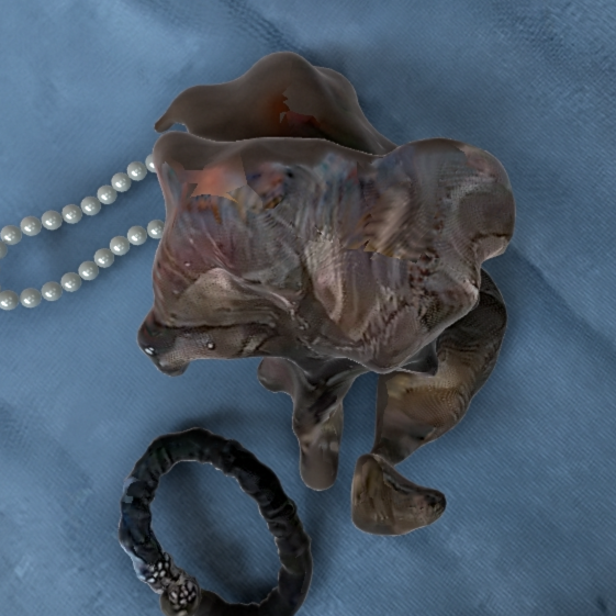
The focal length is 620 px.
Prompt: How far must the end effector travel sideways and vertically to aim directly at point (x=399, y=485)?
Response: Right 0.8 in; down 2.1 in.

Prompt: How far must the end effector travel sideways and vertically to aim directly at the black hair tie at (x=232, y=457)?
Response: Left 0.8 in; down 2.4 in.

Prompt: How far must the end effector travel sideways and vertically to aim directly at point (x=303, y=434)?
Response: Left 0.0 in; down 1.9 in.

Prompt: tcp to the pearl bracelet at (x=30, y=298) along the approach axis, how far
Response: 3.1 in.

Prompt: Which way, and how far, should the hand shift sideways to be centered on the pearl bracelet at (x=30, y=298)?
Response: Left 3.1 in.

Prompt: Is the gripper going to be short of point (x=399, y=485) even after moving 0.63 in in the direction it points? (Y/N)
Response: Y.

